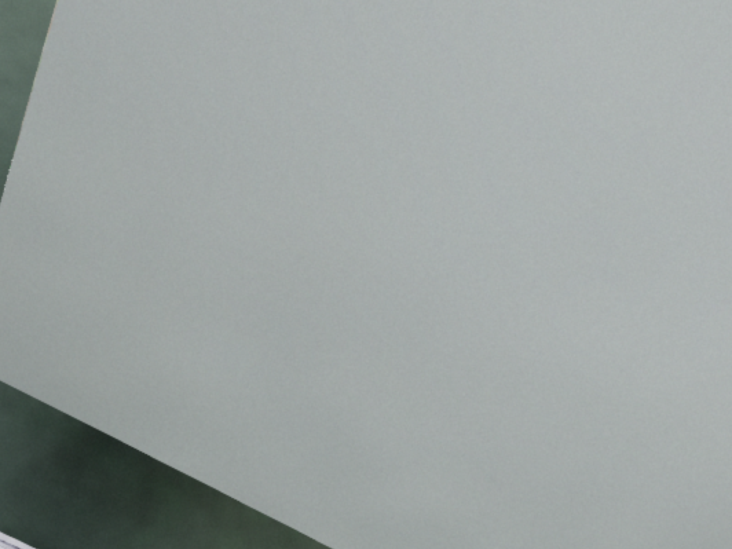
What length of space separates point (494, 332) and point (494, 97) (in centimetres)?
22.6

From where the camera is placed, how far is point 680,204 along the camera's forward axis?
2.102ft

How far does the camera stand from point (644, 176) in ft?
2.076

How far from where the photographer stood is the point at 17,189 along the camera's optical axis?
811 mm

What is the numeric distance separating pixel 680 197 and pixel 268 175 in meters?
0.290

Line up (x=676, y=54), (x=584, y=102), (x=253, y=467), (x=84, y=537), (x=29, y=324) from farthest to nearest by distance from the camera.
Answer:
(x=84, y=537) > (x=253, y=467) > (x=29, y=324) > (x=584, y=102) > (x=676, y=54)

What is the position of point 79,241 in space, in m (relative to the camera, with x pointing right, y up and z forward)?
(-0.248, 0.028, 0.840)

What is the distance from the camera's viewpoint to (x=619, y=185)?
0.643m

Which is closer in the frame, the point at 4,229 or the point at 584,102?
the point at 584,102

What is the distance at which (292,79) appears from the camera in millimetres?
652

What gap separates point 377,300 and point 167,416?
0.335m

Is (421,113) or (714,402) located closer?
(421,113)

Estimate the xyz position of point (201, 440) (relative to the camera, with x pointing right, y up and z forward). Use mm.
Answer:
(-174, -177, 1030)

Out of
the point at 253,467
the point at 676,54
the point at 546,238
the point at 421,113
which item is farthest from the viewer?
the point at 253,467

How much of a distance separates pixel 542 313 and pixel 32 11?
190.5 centimetres

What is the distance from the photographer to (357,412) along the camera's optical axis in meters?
0.913

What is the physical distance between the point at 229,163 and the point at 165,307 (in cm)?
20.4

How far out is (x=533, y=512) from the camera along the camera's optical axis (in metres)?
0.954

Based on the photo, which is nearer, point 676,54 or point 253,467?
point 676,54

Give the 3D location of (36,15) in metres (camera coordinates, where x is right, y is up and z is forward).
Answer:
(-0.773, 0.606, 2.287)

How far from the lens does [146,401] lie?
3.287 ft

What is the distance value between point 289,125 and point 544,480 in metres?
0.434

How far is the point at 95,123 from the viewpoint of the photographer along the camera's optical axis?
73.1cm
